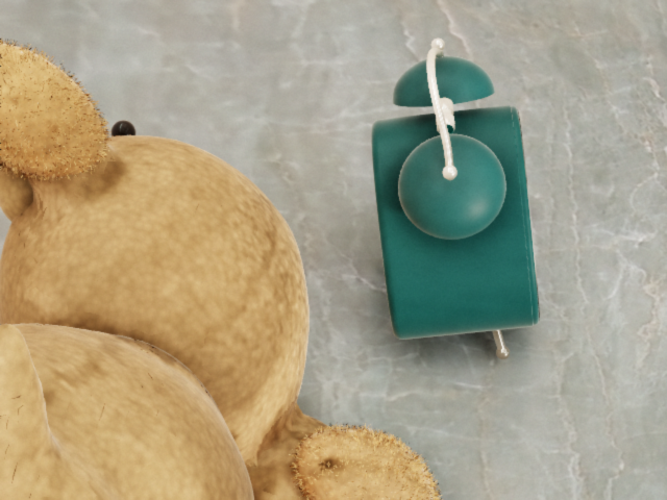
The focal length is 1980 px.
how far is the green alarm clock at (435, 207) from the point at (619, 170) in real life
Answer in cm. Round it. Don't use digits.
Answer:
sixteen centimetres
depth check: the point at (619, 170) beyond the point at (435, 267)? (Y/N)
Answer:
Y
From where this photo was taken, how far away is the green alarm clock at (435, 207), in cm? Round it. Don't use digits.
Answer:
sixty-seven centimetres
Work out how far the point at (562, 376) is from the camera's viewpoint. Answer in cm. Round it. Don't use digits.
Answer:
seventy-three centimetres
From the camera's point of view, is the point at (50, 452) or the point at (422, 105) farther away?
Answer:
the point at (422, 105)
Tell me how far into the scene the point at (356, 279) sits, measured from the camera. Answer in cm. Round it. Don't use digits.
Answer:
seventy-six centimetres
